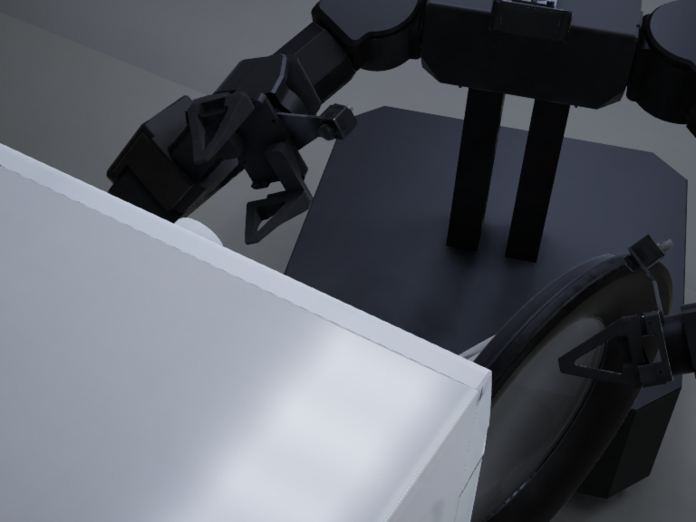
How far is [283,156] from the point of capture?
1177 mm

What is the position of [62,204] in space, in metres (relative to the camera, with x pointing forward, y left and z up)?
(1.009, 0.240, 0.048)

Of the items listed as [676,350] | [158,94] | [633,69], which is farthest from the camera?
[158,94]

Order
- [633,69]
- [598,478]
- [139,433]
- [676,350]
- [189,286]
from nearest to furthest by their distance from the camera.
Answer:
[139,433] → [189,286] → [676,350] → [633,69] → [598,478]

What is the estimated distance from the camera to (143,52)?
2693 millimetres

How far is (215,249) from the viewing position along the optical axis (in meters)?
0.98

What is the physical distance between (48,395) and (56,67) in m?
1.90

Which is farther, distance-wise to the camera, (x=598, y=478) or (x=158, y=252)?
(x=598, y=478)

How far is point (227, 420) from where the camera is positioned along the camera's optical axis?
0.85 m

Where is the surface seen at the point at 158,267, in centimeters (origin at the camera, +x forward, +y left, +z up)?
(95.8, 15.2, -0.5)

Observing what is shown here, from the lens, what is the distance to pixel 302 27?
110.22 inches

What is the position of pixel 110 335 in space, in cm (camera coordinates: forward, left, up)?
(90.1, 17.9, -5.6)

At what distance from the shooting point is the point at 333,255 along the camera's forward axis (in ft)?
6.12

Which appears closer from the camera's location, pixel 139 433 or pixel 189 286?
pixel 139 433

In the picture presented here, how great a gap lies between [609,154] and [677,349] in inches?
40.98

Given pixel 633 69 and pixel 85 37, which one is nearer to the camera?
pixel 633 69

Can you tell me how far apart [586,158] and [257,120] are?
1.03 meters

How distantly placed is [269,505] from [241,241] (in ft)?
4.84

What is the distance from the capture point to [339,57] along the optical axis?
1502mm

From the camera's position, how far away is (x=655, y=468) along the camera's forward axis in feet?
6.26

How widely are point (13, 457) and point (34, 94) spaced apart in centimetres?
186.1

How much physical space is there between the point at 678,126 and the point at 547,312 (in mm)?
1566

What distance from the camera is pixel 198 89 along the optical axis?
8.529ft
